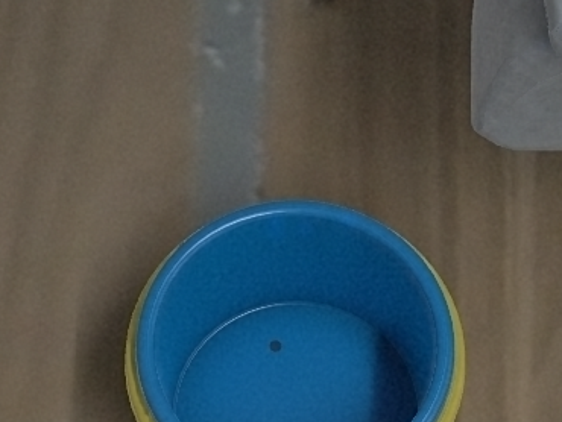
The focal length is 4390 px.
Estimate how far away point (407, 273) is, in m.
1.053
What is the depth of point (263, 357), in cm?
109.1
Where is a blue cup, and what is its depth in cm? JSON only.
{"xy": [337, 363], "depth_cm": 109.0}
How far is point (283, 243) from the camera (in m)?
1.068
